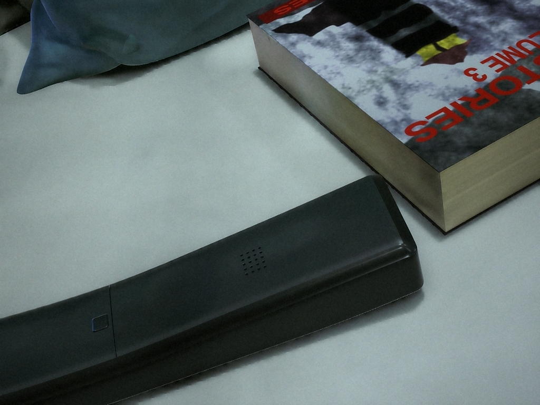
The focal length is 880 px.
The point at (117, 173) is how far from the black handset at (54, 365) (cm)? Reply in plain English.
The distance is about 13.6 cm.
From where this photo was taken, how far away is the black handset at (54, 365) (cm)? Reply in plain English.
About 31.8 cm from the camera.
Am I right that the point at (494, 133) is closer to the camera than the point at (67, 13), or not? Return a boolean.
true
